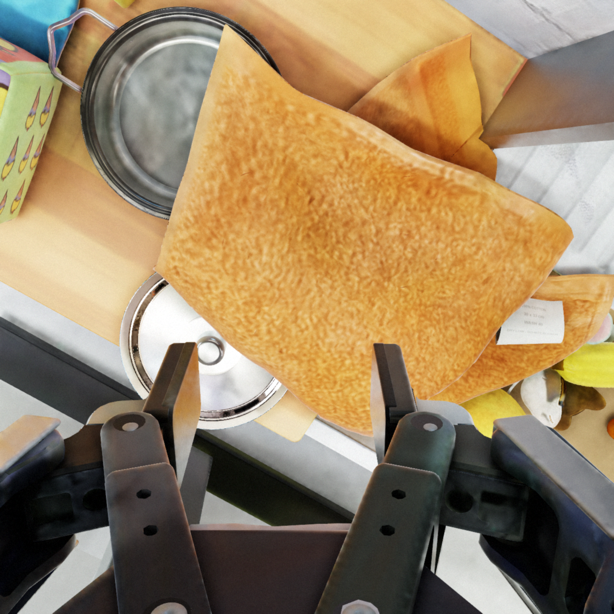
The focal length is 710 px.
Is pixel <448, 172> less than 30 in out from the lens? (yes/no) Answer: yes
Is the orange cloth at <375, 246> less than 30 in out from the lens? (yes/no) Answer: yes
Is pixel <208, 578> less than 8 in out from the lens? (yes/no) Answer: yes
Is pixel <536, 368> less than 9.3 in out from the lens? (yes/no) Answer: no
